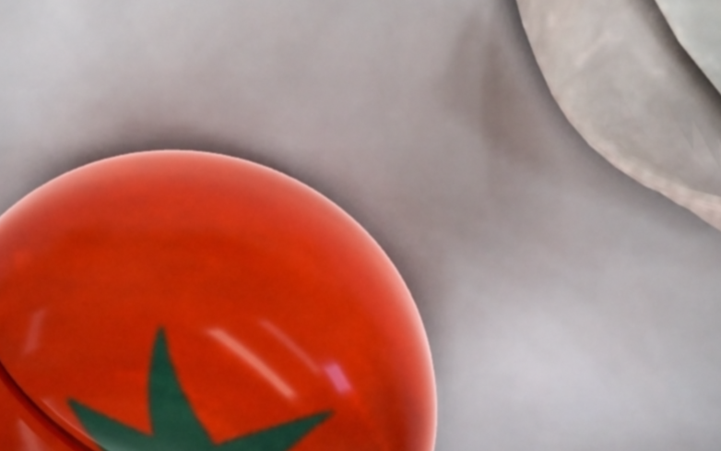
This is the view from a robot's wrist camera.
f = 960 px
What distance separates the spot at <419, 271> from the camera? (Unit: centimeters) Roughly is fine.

13 cm

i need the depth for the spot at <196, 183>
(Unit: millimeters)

102 mm

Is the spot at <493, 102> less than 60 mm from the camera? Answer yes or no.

no

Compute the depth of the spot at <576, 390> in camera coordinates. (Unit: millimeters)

143 mm

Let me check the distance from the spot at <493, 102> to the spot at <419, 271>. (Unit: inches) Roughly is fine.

1 in

